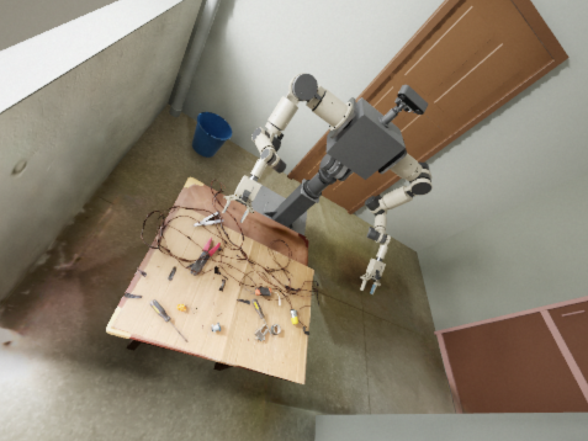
between the red handled wire stripper located at column 200, row 262 and the blue pail located at column 217, row 127 which is further from camera
The blue pail, it's more distant.
between the surface at column 302, row 1 and the surface at column 387, row 86 which is further from camera
The surface at column 387, row 86, it's more distant.
between the surface at column 296, row 51 and the surface at column 211, row 286 which is further from camera
The surface at column 296, row 51, it's more distant.
between the surface at column 234, row 27 and the surface at column 206, row 243 which is further from camera
The surface at column 234, row 27, it's more distant.
